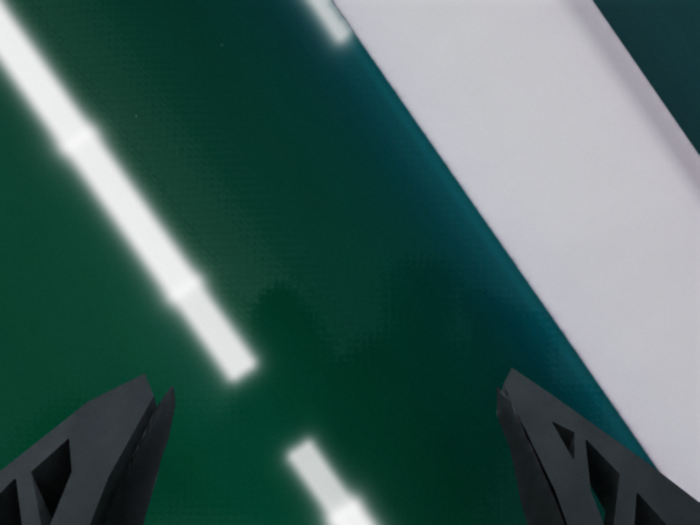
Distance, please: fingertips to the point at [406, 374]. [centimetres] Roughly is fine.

Approximately 5 cm.

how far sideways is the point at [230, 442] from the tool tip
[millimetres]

26 mm left or so.

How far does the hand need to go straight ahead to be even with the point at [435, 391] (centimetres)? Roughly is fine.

3 cm forward.

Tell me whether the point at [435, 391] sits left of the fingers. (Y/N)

N

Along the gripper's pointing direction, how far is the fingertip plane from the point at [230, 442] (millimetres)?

I'd say 31 mm.

